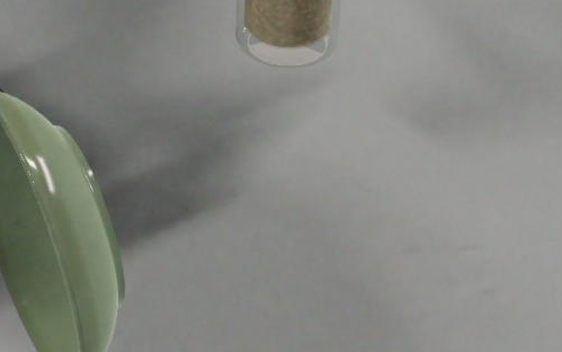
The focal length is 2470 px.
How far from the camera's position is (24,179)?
0.799 meters

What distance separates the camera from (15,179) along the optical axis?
802mm

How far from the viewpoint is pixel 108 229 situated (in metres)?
0.745

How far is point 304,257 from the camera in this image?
898mm

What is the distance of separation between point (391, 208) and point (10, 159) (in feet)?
0.601

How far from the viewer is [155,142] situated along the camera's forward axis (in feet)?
3.124

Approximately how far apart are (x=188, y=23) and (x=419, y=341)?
21.9 cm

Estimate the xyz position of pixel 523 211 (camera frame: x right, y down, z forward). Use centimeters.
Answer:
(9.0, 1.3, 93.0)

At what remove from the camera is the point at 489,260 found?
904 millimetres

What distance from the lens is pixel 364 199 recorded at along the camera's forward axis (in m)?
0.930

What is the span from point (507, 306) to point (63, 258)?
218 mm

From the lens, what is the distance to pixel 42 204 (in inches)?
28.34

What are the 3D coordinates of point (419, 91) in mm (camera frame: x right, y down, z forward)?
(55, -33, 992)
